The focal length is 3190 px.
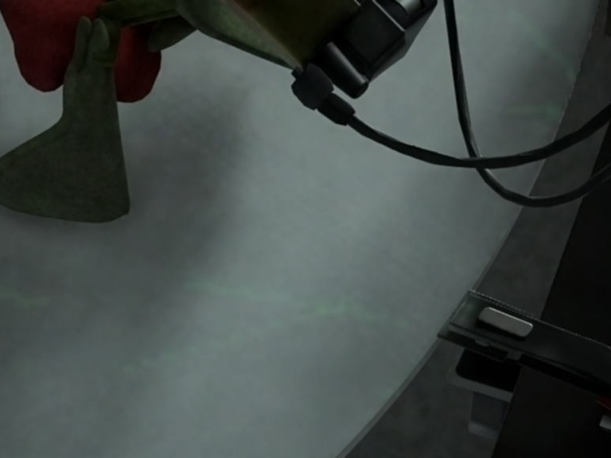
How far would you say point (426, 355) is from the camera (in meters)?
1.48

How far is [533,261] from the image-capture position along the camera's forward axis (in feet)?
7.36

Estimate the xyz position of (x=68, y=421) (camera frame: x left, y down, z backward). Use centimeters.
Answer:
(11.0, 8.9, -147.0)

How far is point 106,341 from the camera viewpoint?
4.856 feet

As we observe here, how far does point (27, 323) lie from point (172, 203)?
3.47 inches

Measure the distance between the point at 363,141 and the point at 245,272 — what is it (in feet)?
0.28

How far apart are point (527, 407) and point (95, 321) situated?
0.704 feet

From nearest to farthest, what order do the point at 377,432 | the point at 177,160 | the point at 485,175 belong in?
the point at 485,175, the point at 177,160, the point at 377,432

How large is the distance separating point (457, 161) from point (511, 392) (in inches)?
8.07

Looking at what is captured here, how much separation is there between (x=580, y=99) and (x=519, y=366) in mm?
854

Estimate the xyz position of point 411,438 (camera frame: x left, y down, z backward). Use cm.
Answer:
(-7.4, 14.6, -221.4)

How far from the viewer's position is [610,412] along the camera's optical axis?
4.563ft

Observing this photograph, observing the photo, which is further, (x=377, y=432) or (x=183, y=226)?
(x=377, y=432)

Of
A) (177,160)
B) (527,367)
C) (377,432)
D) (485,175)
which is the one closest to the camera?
(485,175)

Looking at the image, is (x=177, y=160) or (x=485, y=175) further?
(x=177, y=160)

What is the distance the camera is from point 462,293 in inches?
58.22

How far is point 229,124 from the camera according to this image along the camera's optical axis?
150.6 centimetres

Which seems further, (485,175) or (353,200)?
(353,200)

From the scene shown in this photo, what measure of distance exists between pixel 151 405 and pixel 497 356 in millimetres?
183

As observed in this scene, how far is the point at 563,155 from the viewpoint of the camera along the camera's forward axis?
89.12 inches

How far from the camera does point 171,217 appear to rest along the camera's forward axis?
1.50 metres

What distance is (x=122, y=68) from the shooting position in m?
1.45

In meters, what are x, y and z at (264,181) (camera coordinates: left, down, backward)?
(0.019, -0.022, -1.498)
